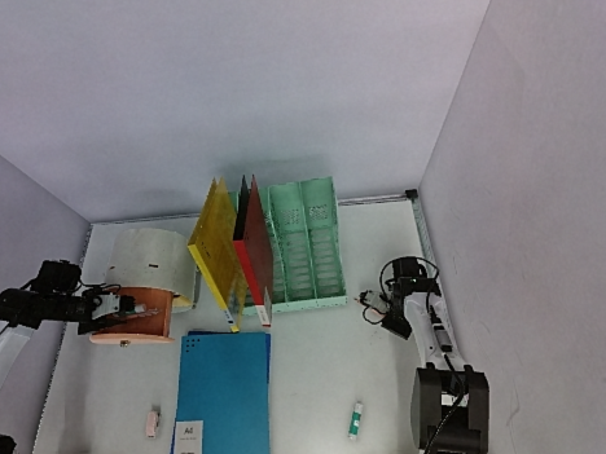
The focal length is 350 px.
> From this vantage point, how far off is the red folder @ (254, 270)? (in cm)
Roughly 74.9 centimeters.
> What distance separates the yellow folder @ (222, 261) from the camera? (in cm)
Roughly 80.4 centimeters.
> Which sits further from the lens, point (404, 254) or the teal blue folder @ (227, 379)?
Point (404, 254).
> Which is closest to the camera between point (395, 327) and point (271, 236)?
Point (395, 327).
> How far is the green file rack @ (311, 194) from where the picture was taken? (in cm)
Roughly 93.9 centimeters.
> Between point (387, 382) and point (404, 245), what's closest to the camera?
Point (387, 382).
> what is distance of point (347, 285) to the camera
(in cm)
Roughly 103.3 centimeters.
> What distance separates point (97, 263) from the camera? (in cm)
Roughly 112.8 centimeters.
